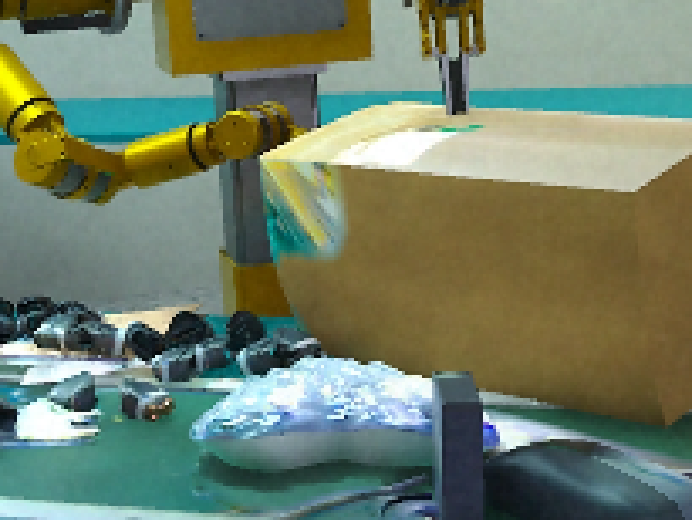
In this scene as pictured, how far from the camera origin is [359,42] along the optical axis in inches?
104.28

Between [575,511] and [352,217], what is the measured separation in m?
0.60

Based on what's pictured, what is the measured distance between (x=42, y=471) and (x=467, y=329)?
19.98 inches

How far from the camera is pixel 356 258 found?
2108 millimetres

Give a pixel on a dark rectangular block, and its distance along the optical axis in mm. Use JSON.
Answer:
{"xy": [467, 444], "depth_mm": 1624}

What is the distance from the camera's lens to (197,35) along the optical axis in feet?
8.48

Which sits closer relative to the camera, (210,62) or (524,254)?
(524,254)

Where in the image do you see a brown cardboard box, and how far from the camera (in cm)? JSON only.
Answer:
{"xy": [676, 295], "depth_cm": 188.2}

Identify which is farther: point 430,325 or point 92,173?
point 92,173

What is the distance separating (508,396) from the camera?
203.5 centimetres

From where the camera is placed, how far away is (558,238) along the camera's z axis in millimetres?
1884

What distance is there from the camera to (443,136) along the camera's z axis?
6.851ft

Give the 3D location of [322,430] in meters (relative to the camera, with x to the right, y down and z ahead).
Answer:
(-0.024, 0.177, 1.824)

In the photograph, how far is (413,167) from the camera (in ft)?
6.62

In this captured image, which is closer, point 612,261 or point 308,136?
point 612,261

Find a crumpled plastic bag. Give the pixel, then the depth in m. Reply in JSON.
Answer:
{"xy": [285, 406], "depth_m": 1.839}

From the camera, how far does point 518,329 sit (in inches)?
77.45

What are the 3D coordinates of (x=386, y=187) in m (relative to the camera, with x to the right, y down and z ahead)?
(0.047, -0.084, 2.039)

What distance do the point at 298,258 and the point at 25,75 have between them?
52.7cm

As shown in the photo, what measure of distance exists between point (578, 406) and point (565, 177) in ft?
0.88
